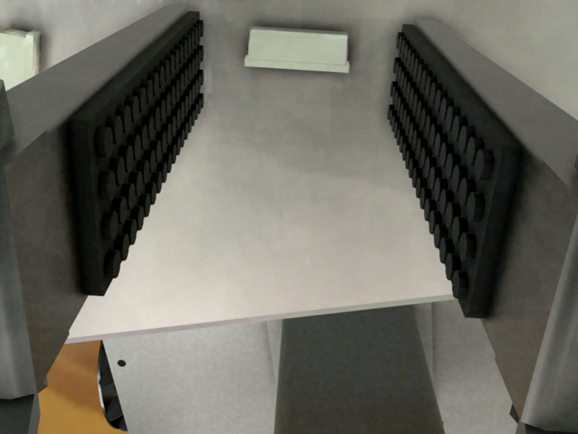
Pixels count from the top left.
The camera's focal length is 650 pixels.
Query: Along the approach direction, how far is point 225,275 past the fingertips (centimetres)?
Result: 1.3 cm
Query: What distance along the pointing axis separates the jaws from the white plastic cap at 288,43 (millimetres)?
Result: 8 mm
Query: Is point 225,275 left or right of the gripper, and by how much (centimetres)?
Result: left: 1.9 cm
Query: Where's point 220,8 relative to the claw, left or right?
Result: left
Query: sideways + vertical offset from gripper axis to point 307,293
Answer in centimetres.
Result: right: 0.3 cm; down: 6.2 cm
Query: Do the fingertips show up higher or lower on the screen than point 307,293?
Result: higher
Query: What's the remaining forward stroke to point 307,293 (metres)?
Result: 0.013 m
